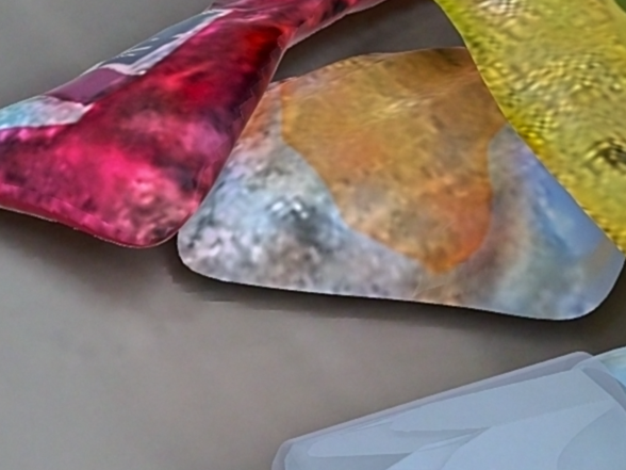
i need the depth for the surface at (x=3, y=88)
Answer in inches.
=> ~14.8 inches.
How far off is the surface at (x=262, y=73) from whoever took this picture, in inches?
=> ~13.3 inches.
From where this photo was taken, how far away is the surface at (x=290, y=161), in inches?
=> ~13.0 inches.
How far from the surface at (x=341, y=108) is the surface at (x=126, y=41), in inches?
=> ~2.8 inches.
